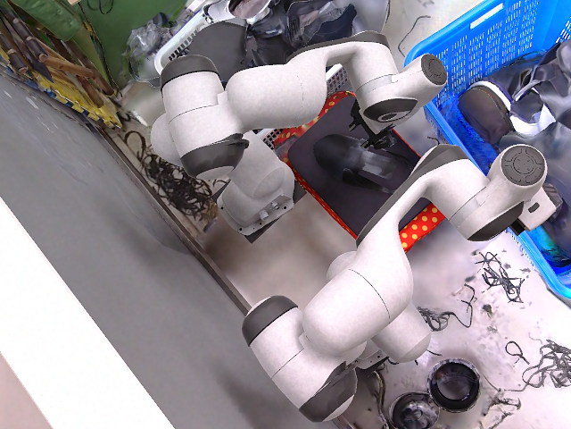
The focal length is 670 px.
* **farther from camera (pixel <126, 89> vs the round open container at pixel <446, 392>):** pixel <126, 89>
* **farther from camera (pixel <214, 123> vs pixel <479, 396>):** pixel <479, 396>
* **farther from camera (pixel <302, 385> vs pixel <96, 55>):** pixel <96, 55>
* **farther from camera (pixel <489, 273> vs pixel <54, 349>):** pixel <489, 273>
* **pixel <126, 89> ↔ the round open container at pixel <446, 392> distance (feet):** 4.4
* **pixel <96, 55> ↔ pixel <54, 349> distance (feet):** 4.3
